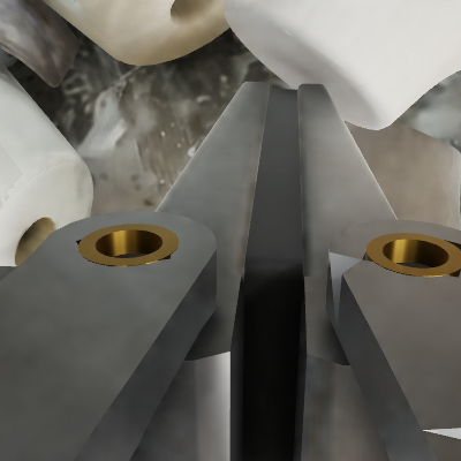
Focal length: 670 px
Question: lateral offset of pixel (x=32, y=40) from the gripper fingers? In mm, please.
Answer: 66 mm to the left

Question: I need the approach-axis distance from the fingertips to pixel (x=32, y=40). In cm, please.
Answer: about 7.3 cm

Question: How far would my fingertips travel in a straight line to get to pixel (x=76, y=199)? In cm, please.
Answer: about 9.0 cm

